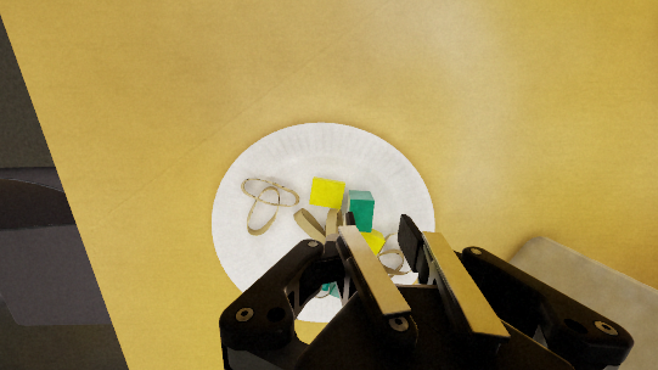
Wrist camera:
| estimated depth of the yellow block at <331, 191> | 230 millimeters. |
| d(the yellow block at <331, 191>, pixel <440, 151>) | 117 millimeters. |
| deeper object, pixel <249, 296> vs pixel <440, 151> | Pixel <440, 151>. |
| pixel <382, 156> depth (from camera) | 214 millimeters. |
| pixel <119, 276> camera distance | 281 millimeters. |
